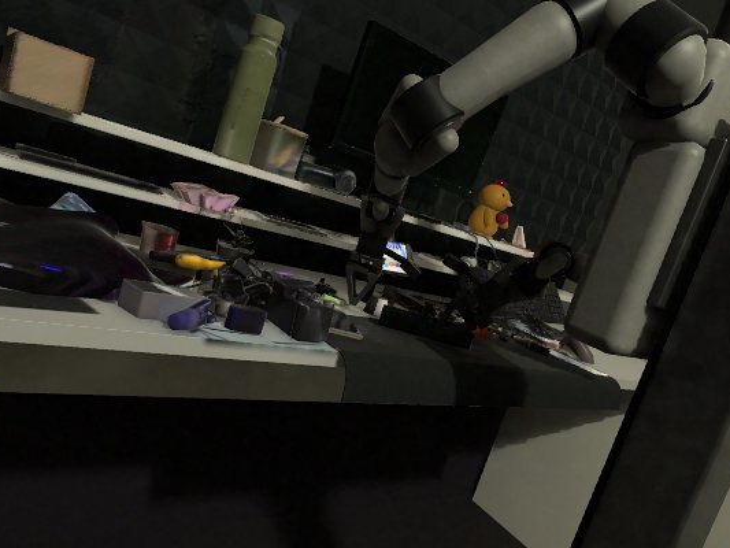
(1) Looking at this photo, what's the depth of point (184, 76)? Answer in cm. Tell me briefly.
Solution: Around 114.4 cm.
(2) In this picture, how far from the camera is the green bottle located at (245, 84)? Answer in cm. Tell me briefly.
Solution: About 104.5 cm.
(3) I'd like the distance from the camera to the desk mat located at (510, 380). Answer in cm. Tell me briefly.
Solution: Close to 106.7 cm.
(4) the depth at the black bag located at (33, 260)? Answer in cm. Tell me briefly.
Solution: I'd estimate 68.9 cm.
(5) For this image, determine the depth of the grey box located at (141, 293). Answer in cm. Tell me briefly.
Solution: 70.4 cm.
